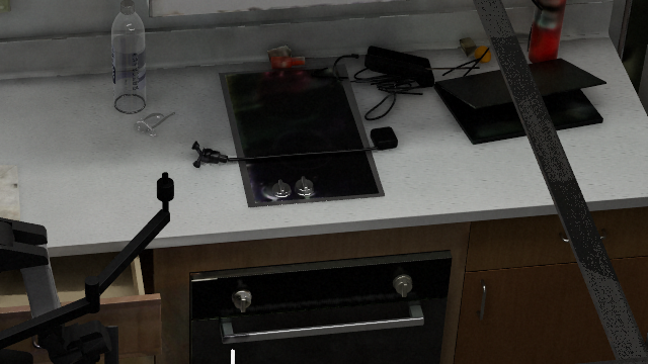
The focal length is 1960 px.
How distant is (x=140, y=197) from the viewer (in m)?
4.383

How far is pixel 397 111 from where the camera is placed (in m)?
4.659

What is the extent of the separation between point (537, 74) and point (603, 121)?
0.646 feet

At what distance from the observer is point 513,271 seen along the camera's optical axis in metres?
4.576

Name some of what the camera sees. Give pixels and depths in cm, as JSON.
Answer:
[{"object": "oven knob", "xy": [243, 301], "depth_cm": 440.3}, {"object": "power brick", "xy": [404, 62], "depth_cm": 474.9}, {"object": "clear water bottle", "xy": [134, 67], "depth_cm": 451.7}]

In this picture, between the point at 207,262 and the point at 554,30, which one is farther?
the point at 554,30

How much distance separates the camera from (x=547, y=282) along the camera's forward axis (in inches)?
181.87

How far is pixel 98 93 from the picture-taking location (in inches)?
183.55

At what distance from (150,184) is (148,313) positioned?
346mm

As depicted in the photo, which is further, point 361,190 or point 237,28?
point 237,28

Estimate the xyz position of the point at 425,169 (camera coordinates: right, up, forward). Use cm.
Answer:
(23.4, 2.9, 450.2)

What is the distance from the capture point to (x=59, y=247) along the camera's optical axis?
4.251 metres

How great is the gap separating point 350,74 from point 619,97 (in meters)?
0.652

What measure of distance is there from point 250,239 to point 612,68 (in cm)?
108.2

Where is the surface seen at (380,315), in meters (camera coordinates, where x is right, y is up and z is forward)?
(0.131, -0.312, 4.559)

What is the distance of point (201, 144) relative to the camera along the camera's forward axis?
4535 millimetres

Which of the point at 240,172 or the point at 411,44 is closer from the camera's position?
the point at 240,172

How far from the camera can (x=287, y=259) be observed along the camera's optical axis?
4423 millimetres
